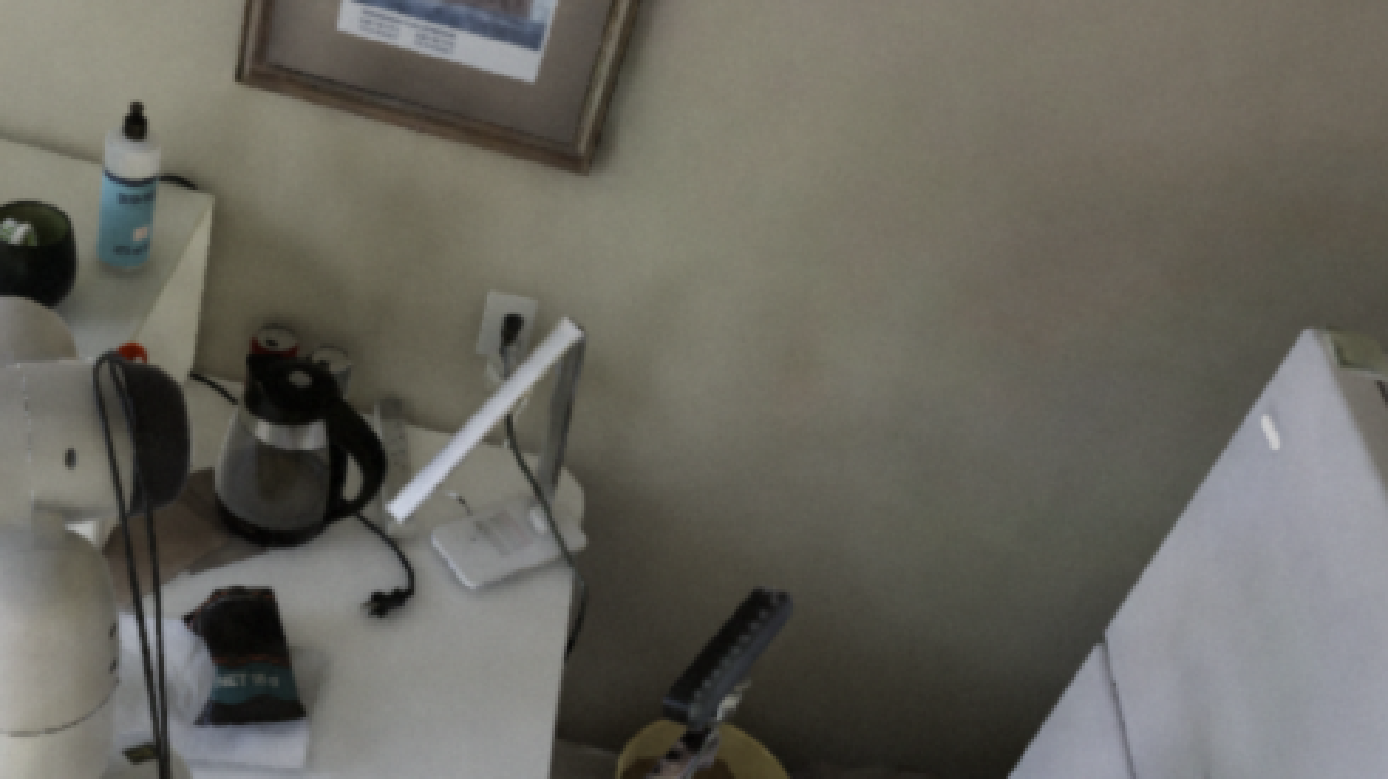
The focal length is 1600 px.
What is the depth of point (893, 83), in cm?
193.2
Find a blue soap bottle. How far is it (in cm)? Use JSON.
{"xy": [137, 160], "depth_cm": 180.4}
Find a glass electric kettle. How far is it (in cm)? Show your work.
Position in the image: (298, 423)
Endpoints: (281, 543), (329, 371)
Size in pixels = √((329 − 281)² + (543 − 371)²) = 179 px
True size ≈ 23.1 cm
Distance = focal length × true size / size in pixels = 1600 × 23.1 / 179 = 206.5 cm
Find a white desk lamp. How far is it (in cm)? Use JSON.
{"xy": [519, 383], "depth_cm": 193.2}
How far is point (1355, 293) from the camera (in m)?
2.076
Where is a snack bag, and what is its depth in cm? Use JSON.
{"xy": [230, 618], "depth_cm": 184.6}
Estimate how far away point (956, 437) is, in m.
2.259
